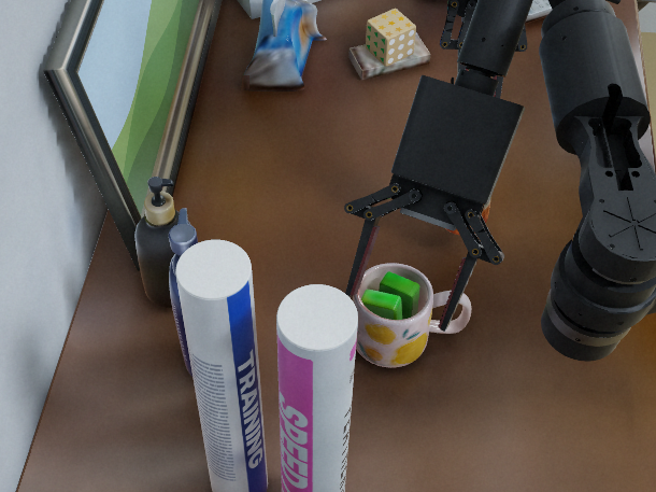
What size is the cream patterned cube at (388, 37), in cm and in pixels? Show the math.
Physical size ~ 8.8 cm
Edge pixels: (366, 48), (414, 25)
Size in the image = sqrt((414 - 366)**2 + (48 - 25)**2) = 53 px
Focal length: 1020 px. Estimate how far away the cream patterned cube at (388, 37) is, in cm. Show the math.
Depth = focal length * physical size / size in the image = 1020 * 8.8 / 53 = 169.4 cm
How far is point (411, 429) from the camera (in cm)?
124.2
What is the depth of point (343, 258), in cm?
141.0
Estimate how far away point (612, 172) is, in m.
0.764
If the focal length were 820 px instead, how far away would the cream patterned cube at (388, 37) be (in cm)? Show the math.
Depth = focal length * physical size / size in the image = 820 * 8.8 / 53 = 136.2 cm
